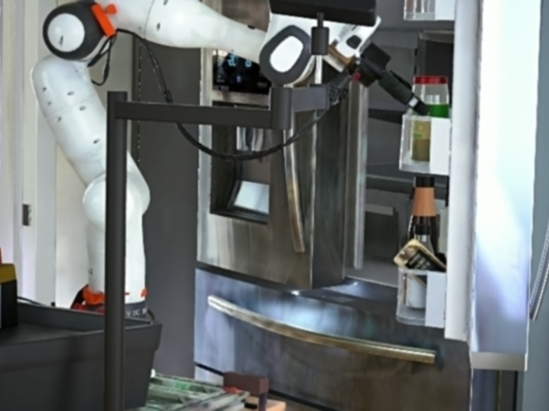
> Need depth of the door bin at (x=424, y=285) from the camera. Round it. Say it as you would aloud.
two hundred fifty-five centimetres
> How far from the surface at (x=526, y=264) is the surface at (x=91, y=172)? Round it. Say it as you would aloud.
eighty-five centimetres
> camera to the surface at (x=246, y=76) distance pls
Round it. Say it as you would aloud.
three hundred thirty-four centimetres
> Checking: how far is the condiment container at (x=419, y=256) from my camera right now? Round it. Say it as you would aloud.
two hundred fifty-six centimetres
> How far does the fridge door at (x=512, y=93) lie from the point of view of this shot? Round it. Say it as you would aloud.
two hundred forty-four centimetres
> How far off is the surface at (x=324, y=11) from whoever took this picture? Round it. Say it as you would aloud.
two hundred twenty-nine centimetres
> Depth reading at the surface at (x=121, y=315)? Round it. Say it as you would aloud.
two hundred thirty-three centimetres
